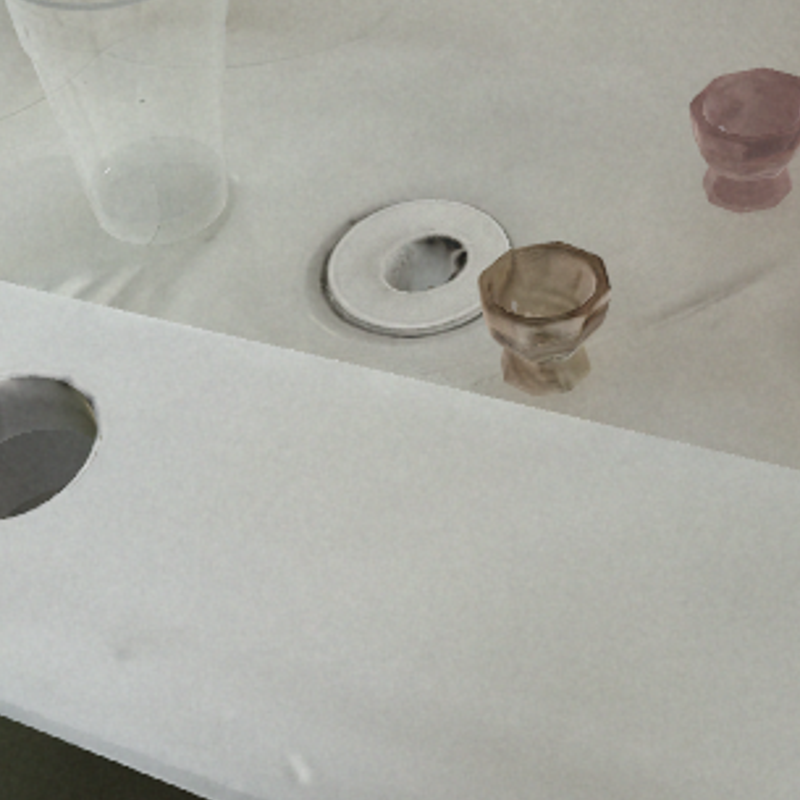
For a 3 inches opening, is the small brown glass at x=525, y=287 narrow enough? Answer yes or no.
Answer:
Yes
